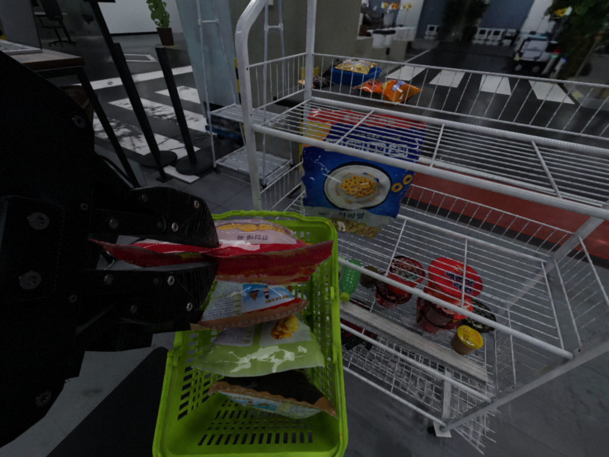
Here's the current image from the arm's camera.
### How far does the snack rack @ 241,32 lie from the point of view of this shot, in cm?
38.9

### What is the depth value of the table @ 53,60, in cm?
92.5

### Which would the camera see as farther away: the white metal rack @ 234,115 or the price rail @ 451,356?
white metal rack

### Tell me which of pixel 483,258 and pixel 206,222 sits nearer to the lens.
pixel 206,222

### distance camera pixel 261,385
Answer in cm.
34.7

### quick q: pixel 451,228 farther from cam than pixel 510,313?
Yep

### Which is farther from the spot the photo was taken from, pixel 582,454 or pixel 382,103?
pixel 382,103

